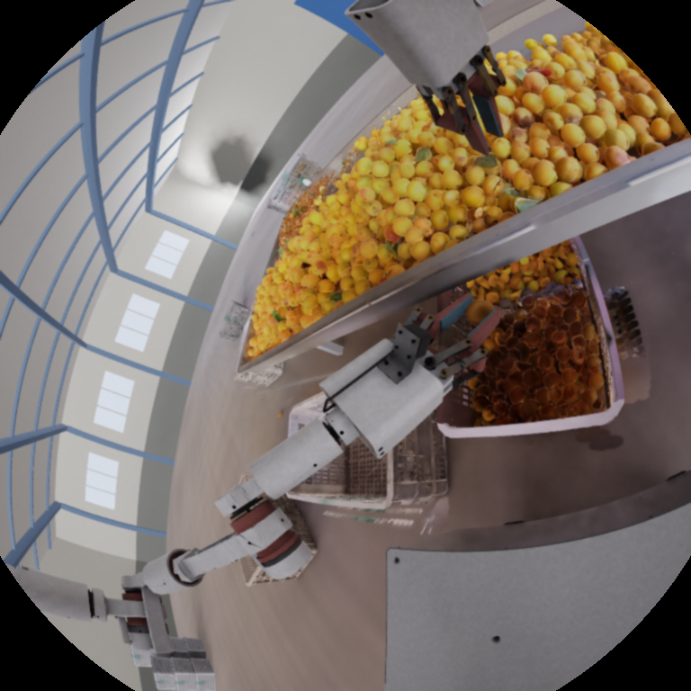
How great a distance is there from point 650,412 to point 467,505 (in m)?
0.525

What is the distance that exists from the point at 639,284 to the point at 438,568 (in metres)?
0.750

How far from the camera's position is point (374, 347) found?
0.272 metres

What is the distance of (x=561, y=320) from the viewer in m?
0.496

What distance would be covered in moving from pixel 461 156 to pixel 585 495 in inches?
28.56

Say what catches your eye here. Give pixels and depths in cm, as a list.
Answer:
- empty crate [410, 494]: 59.2 cm
- plastic basket [462, 418]: 55.0 cm

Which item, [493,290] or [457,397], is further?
[493,290]

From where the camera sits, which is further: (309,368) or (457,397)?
(309,368)

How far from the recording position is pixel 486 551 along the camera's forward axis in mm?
236

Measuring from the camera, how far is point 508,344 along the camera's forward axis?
0.508 meters

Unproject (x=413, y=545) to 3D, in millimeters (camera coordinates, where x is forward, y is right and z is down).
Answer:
(340, 104, 305)

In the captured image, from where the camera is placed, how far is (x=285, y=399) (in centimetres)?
175.7

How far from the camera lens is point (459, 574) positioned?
245mm

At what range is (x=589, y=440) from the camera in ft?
1.411

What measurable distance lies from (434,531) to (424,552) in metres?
0.474

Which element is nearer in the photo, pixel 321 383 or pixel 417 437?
pixel 321 383

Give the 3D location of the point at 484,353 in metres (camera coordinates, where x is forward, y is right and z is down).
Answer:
(0.240, 0.131, 0.007)

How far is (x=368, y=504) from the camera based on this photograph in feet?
1.897
